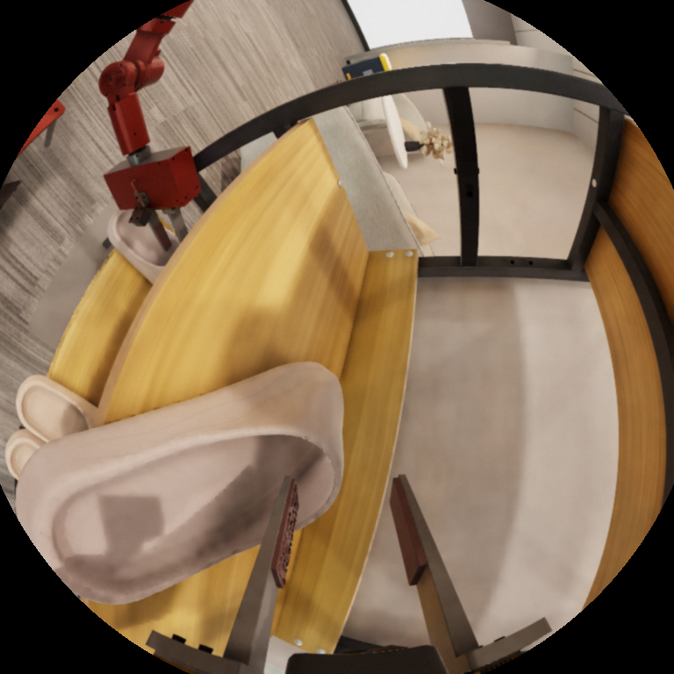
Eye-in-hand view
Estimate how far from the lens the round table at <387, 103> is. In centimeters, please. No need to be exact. Roughly 97cm
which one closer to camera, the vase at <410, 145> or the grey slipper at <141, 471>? The grey slipper
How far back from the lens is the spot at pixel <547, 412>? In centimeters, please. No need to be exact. Roughly 23cm
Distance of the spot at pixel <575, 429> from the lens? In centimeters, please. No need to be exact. Roughly 20cm
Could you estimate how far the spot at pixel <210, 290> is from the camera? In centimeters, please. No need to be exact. Roughly 13cm
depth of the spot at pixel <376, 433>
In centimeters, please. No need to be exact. Roughly 26cm
